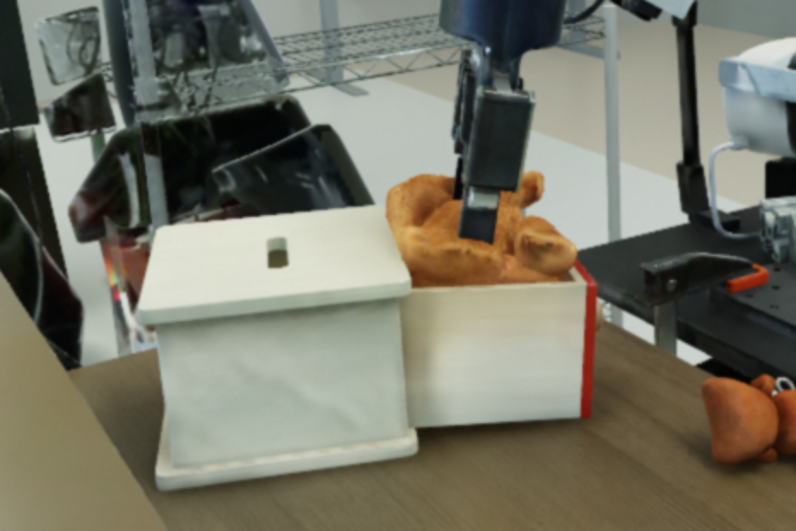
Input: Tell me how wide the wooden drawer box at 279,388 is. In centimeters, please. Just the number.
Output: 13.6
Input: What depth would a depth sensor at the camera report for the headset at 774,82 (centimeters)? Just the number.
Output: 91.7
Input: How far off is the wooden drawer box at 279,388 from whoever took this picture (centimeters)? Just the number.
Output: 67.4
